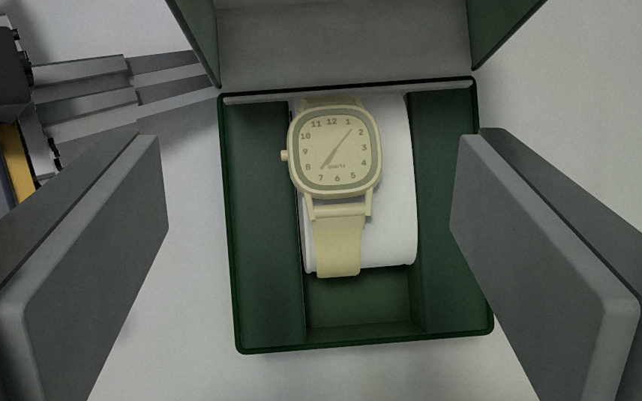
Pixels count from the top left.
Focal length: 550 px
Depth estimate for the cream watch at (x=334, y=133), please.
19.9 cm
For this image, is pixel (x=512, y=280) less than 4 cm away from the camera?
No
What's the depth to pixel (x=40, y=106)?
19.3 cm
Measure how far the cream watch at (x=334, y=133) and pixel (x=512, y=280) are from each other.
13.7 cm
